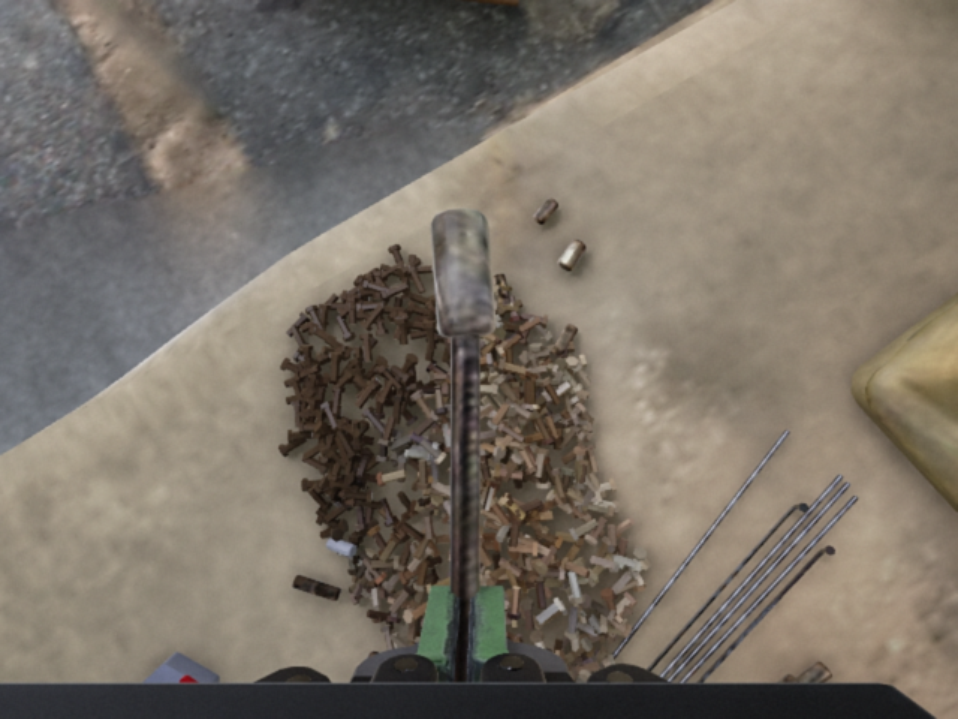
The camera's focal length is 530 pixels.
lateral correction for the dark spoke @ [753, 551]: Right.
gripper advance to level with the dark spoke @ [753, 551]: 9 centimeters.
